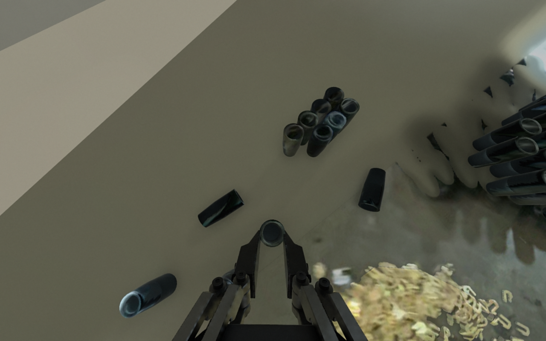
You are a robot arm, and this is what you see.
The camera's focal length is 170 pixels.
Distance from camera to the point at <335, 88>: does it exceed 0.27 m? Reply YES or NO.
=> NO
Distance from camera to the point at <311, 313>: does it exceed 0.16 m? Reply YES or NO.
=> NO
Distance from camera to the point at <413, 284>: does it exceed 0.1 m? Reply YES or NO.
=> YES
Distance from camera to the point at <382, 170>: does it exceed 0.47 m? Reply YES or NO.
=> NO
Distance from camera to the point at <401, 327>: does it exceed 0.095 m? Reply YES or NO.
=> YES
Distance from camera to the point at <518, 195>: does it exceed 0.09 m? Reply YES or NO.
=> YES
